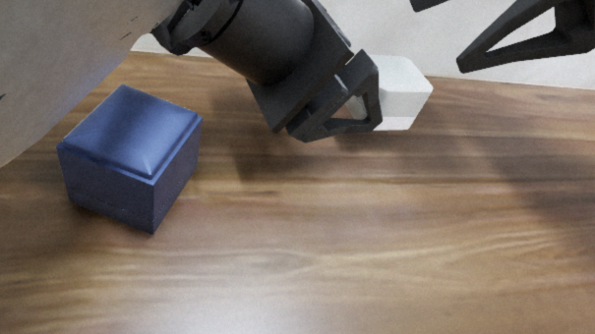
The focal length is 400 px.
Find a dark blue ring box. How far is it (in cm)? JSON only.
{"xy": [110, 162], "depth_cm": 21.3}
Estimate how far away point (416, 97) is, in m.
0.31
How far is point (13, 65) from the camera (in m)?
0.09
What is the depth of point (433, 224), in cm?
30.9
